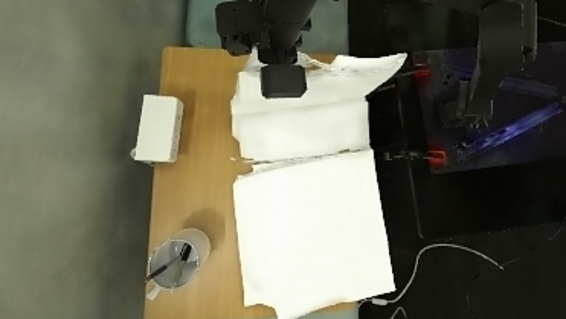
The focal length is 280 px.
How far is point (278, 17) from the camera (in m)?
0.326
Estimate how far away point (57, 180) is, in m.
0.492
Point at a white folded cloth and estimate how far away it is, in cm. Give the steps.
Location: (304, 252)
Opposite edges: (233, 184), (378, 189)
Apparent size = sqrt((378 - 233)**2 + (189 - 184)**2) = 145 px
Real size ~ 36.5 cm
Depth = focal length * real size / apparent size = 280 * 36.5 / 145 = 70.5 cm
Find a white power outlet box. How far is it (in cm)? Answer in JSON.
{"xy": [162, 110], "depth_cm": 59.7}
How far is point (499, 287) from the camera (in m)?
1.482
